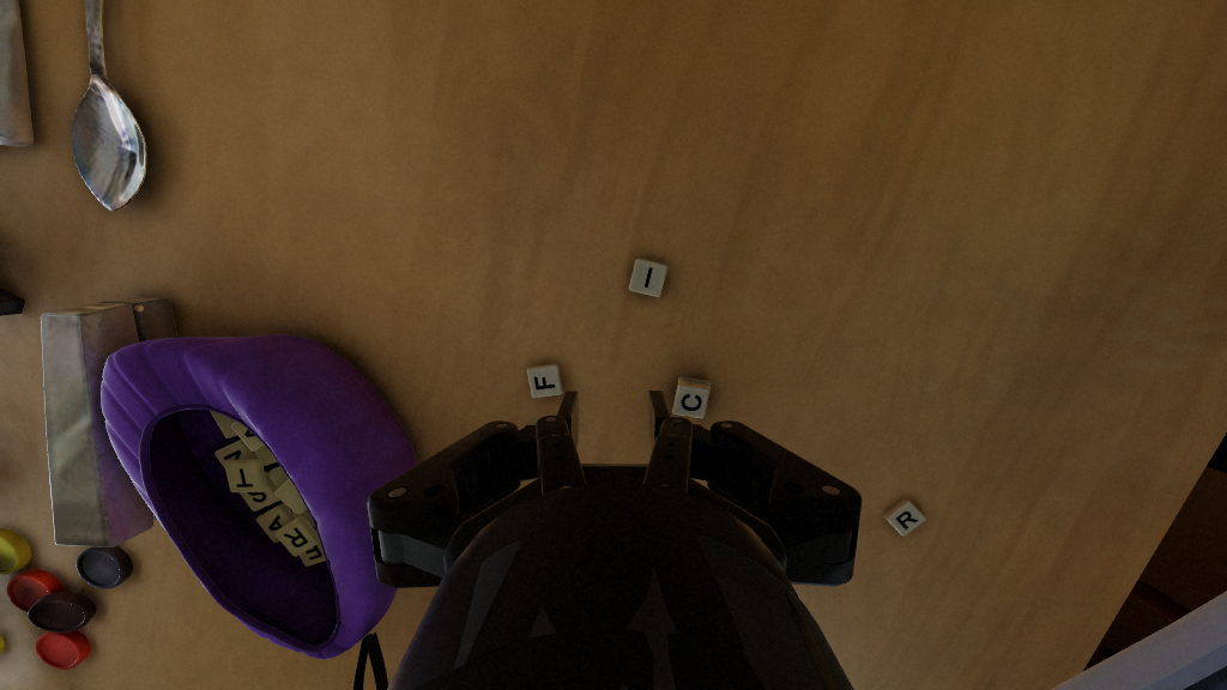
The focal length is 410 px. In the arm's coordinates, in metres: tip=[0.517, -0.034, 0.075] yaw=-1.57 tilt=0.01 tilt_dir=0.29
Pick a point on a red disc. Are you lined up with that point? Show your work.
Red disc: pixel (61, 654)
Where the gripper would land: (614, 385)
Error right in the picture ~ -0.383 m
Error up in the picture ~ -0.193 m
Picture right, in the arm's axes = (cos(yaw), sin(yaw)) = (cos(-1.57), sin(-1.57)) = (0.001, -1.000)
Picture up, in the arm's axes = (-sin(yaw), cos(yaw)) = (1.000, 0.001)
Move = error right * picture right + error up * picture up = -0.383 * (0.001, -1.000) + (-0.193) * (1.000, 0.001) = (-0.193, 0.383) m
Goal = tip + move = (0.517, -0.034) + (-0.193, 0.383) = (0.324, 0.349) m
Distance to move = sqrt((-0.193)**2 + 0.383**2) = 0.429 m
Lined up (within 0.02 m)? 0.429 >= 0.02, so no
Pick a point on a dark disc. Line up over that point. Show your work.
Dark disc: pixel (106, 574)
Where the gripper would land: (614, 385)
Error right in the picture ~ -0.336 m
Error up in the picture ~ -0.128 m
Picture right, in the arm's axes = (cos(yaw), sin(yaw)) = (cos(-1.57), sin(-1.57)) = (0.001, -1.000)
Picture up, in the arm's axes = (-sin(yaw), cos(yaw)) = (1.000, 0.001)
Move = error right * picture right + error up * picture up = -0.336 * (0.001, -1.000) + (-0.128) * (1.000, 0.001) = (-0.128, 0.336) m
Goal = tip + move = (0.517, -0.034) + (-0.128, 0.336) = (0.389, 0.302) m
Distance to move = sqrt((-0.128)**2 + 0.336**2) = 0.360 m
Lined up to begin with (within 0.02 m)? 0.360 >= 0.02, so no
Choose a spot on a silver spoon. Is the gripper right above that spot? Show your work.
Silver spoon: pixel (121, 173)
Where the gripper would land: (614, 385)
Error right in the picture ~ -0.263 m
Error up in the picture ~ 0.121 m
Picture right, in the arm's axes = (cos(yaw), sin(yaw)) = (cos(-1.57), sin(-1.57)) = (0.001, -1.000)
Picture up, in the arm's axes = (-sin(yaw), cos(yaw)) = (1.000, 0.001)
Move = error right * picture right + error up * picture up = -0.263 * (0.001, -1.000) + 0.121 * (1.000, 0.001) = (0.121, 0.263) m
Goal = tip + move = (0.517, -0.034) + (0.121, 0.263) = (0.638, 0.229) m
Distance to move = sqrt(0.121**2 + 0.263**2) = 0.289 m
Lined up (within 0.02 m)? 0.289 >= 0.02, so no
